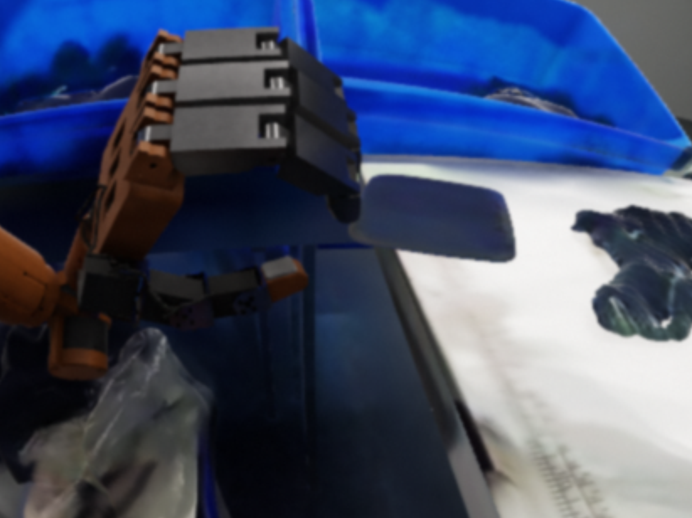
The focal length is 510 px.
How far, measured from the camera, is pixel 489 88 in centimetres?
87.1

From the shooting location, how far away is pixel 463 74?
876 millimetres

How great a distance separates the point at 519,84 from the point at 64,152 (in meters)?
0.80

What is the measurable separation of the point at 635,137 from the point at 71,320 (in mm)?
678

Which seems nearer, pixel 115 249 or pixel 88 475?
pixel 115 249

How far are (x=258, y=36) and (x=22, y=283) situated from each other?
0.27m

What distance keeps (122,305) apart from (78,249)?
0.402 feet

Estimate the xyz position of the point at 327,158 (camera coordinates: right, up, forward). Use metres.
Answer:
(-0.012, 0.062, 0.310)

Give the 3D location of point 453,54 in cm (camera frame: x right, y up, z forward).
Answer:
(18.8, 37.8, 86.6)

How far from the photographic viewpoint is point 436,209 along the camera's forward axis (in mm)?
415

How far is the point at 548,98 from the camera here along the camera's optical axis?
903 mm

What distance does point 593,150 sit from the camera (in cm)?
55.9

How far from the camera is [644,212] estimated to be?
0.39 meters

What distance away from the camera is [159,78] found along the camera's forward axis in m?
0.29

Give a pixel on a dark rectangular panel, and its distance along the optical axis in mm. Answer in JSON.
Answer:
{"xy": [457, 206], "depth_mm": 424}

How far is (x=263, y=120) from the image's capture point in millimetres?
288

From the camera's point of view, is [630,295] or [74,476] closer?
[630,295]
